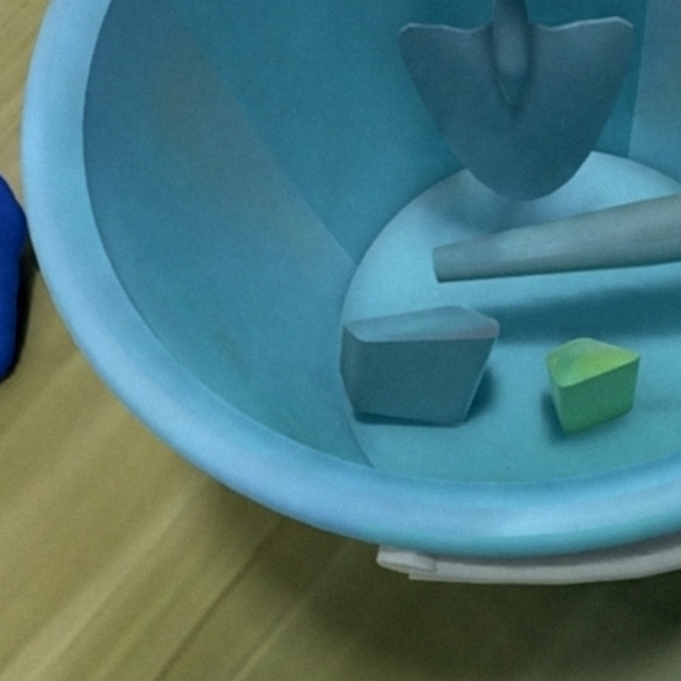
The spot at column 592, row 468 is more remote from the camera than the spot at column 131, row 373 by 141 mm.
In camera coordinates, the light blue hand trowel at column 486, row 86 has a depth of 303 mm.
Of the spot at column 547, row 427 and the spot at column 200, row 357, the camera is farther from the spot at column 547, row 427.
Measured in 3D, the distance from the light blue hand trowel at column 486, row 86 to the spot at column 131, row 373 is 153 mm.
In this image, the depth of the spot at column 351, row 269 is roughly 394 mm.
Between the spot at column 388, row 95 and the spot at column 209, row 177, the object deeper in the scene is the spot at column 388, row 95.
